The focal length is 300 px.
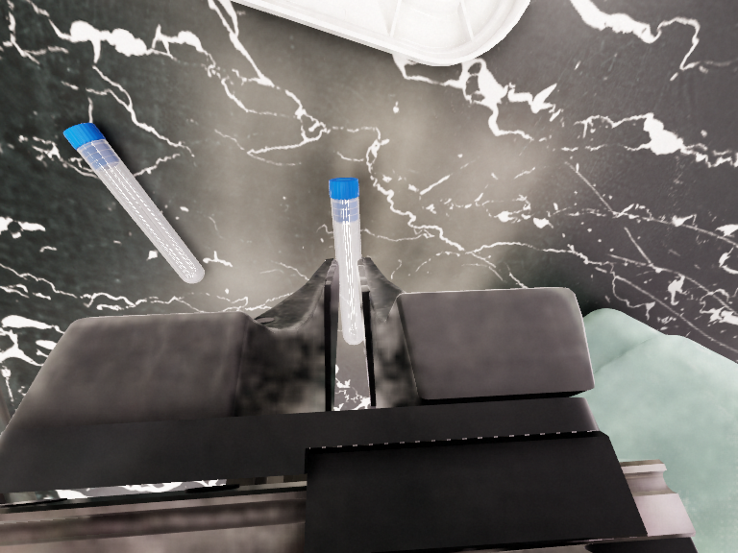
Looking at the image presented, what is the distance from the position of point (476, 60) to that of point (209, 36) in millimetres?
117

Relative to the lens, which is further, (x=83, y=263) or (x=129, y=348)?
(x=83, y=263)

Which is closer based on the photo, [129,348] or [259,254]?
[129,348]

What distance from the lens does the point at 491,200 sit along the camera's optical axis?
0.166 m

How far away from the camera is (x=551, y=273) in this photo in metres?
0.188

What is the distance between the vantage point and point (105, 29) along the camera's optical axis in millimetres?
126

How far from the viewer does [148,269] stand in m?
0.173

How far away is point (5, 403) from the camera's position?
213mm

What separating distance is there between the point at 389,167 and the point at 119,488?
0.338 metres

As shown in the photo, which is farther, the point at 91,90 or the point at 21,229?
the point at 21,229

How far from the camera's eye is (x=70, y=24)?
12.5cm

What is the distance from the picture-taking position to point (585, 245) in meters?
0.181

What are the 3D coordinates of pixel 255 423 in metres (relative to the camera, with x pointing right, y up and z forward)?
(-0.011, -0.014, 0.029)

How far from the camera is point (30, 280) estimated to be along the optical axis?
0.566 feet

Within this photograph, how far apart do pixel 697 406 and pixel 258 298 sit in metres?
0.213

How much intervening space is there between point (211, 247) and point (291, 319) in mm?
119

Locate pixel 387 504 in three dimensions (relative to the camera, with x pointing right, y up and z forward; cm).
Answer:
(0.2, -2.0, 2.7)

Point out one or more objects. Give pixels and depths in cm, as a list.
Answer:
- blue capped test tube (166,246): 15.6 cm
